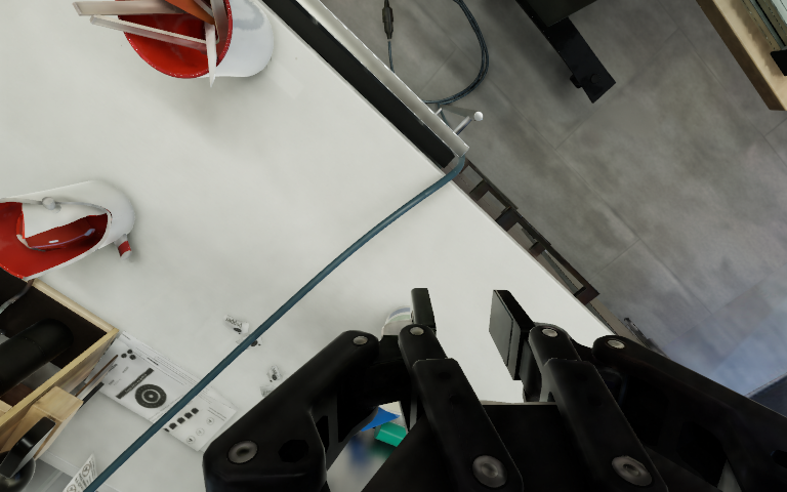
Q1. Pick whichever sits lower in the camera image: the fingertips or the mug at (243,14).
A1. The fingertips.

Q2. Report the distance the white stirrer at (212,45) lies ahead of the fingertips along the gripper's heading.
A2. 7.1 in.

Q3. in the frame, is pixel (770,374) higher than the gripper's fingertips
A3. No.

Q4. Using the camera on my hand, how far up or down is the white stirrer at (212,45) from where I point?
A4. 5.7 in up.

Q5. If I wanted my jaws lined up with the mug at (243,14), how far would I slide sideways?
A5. 6.0 in to the left.

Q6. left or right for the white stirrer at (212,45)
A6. Left.

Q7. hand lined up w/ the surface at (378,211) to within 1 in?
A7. No.

